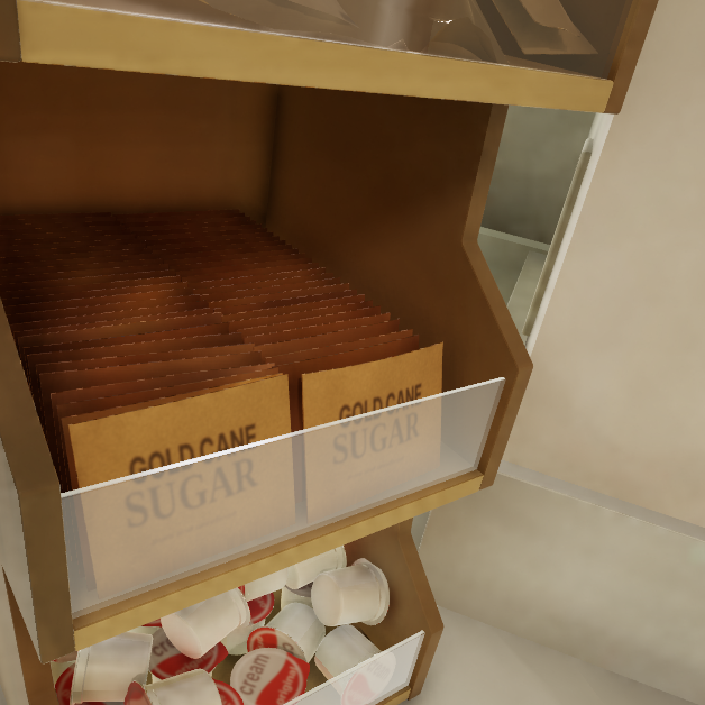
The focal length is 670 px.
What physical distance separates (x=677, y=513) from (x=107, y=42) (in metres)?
0.311

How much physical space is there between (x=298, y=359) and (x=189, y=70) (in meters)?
0.105

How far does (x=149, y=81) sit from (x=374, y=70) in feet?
0.575

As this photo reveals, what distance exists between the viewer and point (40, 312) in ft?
0.675

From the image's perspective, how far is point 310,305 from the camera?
247 mm

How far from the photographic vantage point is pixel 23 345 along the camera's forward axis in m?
0.191

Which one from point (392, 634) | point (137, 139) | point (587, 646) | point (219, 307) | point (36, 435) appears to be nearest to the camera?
point (36, 435)

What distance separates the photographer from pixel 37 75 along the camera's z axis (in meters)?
0.261

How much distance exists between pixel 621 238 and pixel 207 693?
243mm

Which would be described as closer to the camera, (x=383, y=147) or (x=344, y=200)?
(x=383, y=147)

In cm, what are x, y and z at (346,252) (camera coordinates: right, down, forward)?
(-0.3, -4.3, 29.8)

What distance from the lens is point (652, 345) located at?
292 mm

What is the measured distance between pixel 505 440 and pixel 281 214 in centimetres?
16.2

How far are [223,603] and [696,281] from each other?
0.238m

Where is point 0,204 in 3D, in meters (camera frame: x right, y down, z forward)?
(-0.138, -0.057, 0.271)

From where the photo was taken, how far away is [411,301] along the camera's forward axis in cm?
26.8

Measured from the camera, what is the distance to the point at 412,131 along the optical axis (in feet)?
0.835

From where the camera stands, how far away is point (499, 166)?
0.702 metres

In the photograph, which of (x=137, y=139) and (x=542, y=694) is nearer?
(x=137, y=139)

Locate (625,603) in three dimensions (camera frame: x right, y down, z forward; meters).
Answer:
(0.140, 0.129, 0.331)

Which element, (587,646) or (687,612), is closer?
(687,612)

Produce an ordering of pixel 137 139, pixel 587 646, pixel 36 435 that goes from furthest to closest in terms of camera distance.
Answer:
pixel 587 646 > pixel 137 139 > pixel 36 435

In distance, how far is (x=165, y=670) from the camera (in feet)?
0.884
